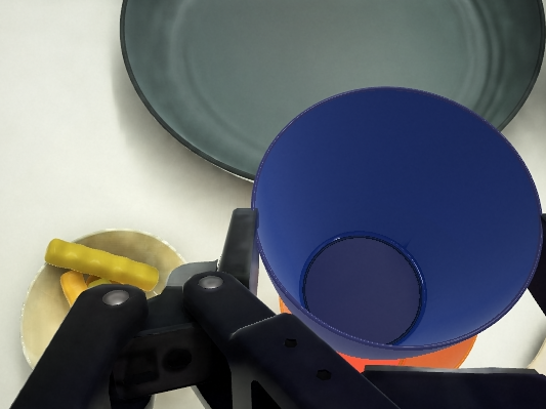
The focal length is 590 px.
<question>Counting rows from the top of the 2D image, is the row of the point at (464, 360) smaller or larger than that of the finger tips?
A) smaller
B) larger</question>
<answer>B</answer>
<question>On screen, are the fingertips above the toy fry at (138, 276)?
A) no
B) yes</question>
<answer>B</answer>
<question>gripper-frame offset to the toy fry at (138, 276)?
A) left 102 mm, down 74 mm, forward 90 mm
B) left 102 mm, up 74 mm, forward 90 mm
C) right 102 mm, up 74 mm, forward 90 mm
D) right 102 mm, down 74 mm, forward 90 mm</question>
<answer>A</answer>
